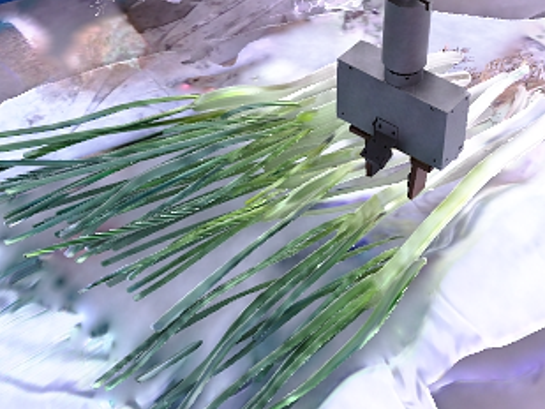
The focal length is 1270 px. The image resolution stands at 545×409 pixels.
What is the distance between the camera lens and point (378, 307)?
4.835ft

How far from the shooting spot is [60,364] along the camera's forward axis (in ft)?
4.834

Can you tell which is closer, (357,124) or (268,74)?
(357,124)

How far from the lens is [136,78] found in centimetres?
186.1

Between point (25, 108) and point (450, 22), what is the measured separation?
2.119 feet

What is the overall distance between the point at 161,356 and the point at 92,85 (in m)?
0.530

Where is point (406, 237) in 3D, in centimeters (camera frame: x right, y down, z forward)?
(16.8, 4.1, 159.4)

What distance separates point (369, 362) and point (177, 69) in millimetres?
626

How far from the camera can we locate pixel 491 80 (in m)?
1.733

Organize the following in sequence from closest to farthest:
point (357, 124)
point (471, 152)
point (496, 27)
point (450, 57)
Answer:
point (357, 124) < point (471, 152) < point (450, 57) < point (496, 27)

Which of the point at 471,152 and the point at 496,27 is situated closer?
the point at 471,152

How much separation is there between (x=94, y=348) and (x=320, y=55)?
2.033ft

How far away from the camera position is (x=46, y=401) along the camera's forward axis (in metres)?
1.437

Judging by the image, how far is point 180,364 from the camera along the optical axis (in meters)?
1.464

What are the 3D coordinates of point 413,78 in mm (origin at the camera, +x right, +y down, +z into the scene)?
(148, -132, 1337)

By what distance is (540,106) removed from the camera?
167.0 cm

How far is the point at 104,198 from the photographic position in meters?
1.574
